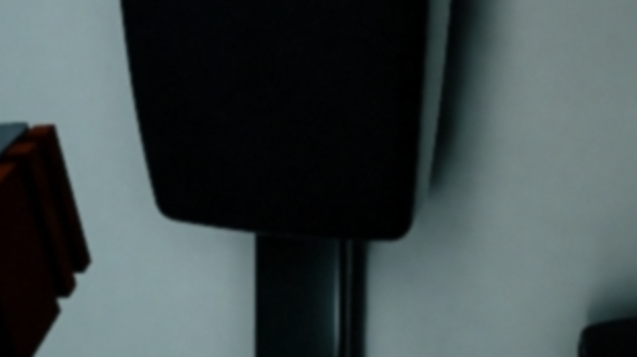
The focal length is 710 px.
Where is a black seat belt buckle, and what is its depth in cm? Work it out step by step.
Location: (266, 15)
Endpoints: (136, 124), (436, 124)
Size in the image = 436 − 136 = 300 px
Physical size ≈ 4.8 cm
Distance from the camera = focal length × physical size / size in the image = 710 × 4.8 / 300 = 11.4 cm
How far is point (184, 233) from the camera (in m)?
0.145
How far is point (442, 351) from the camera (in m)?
0.139
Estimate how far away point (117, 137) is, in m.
0.145
